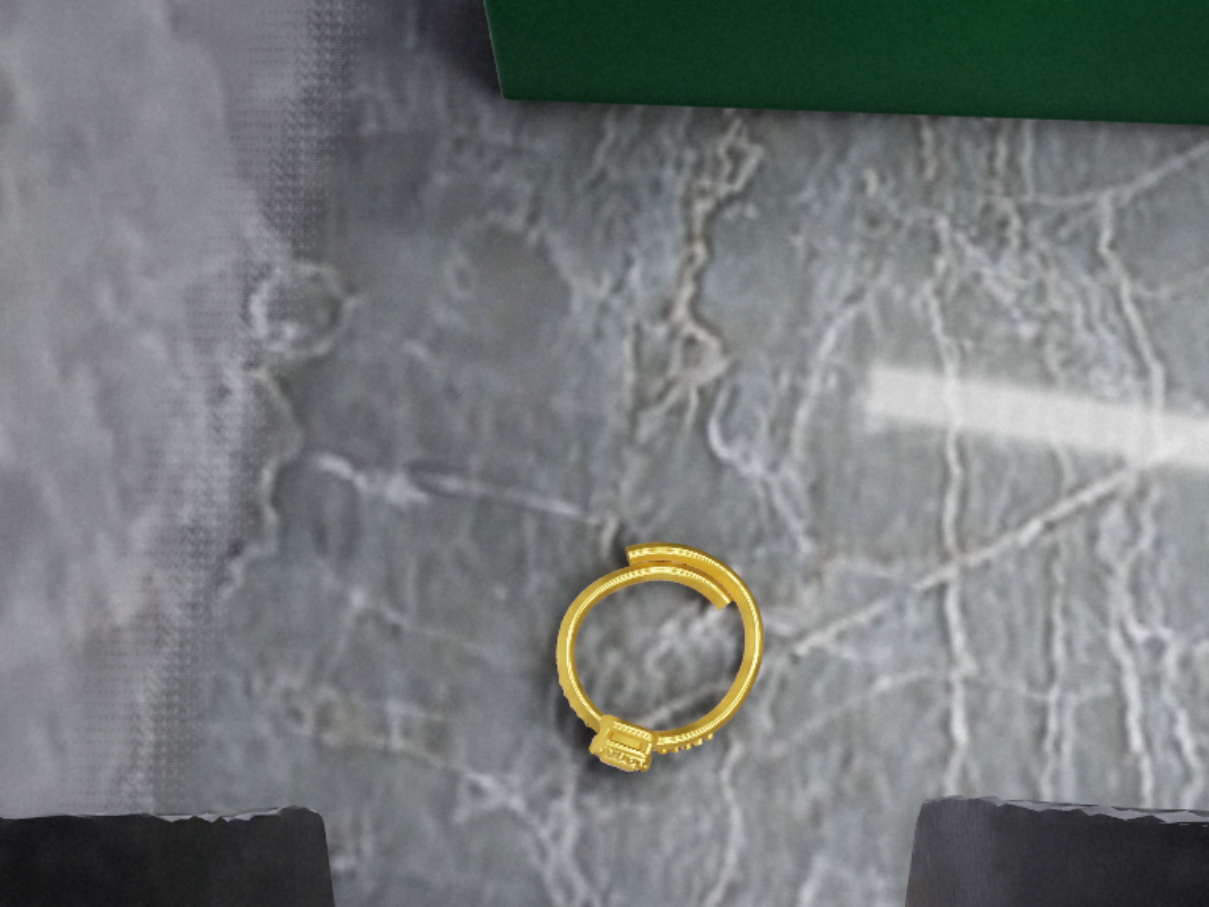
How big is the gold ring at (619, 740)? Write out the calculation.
Actual span ≈ 2.2 cm
Opposite edges: (588, 725), (736, 573)
Span in the image = √((736 − 588)² + (725 − 573)²) = 212 px
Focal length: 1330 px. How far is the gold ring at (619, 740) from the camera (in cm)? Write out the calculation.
Depth = focal length × actual span ÷ span in the image = 1330 × 2.2 ÷ 212 = 13.8 cm
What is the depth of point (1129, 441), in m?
0.144
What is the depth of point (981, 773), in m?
0.139
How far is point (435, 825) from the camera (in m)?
0.138
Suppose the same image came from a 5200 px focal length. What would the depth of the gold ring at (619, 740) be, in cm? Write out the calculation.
Depth = focal length × actual span ÷ span in the image = 5200 × 2.2 ÷ 212 = 54.0 cm
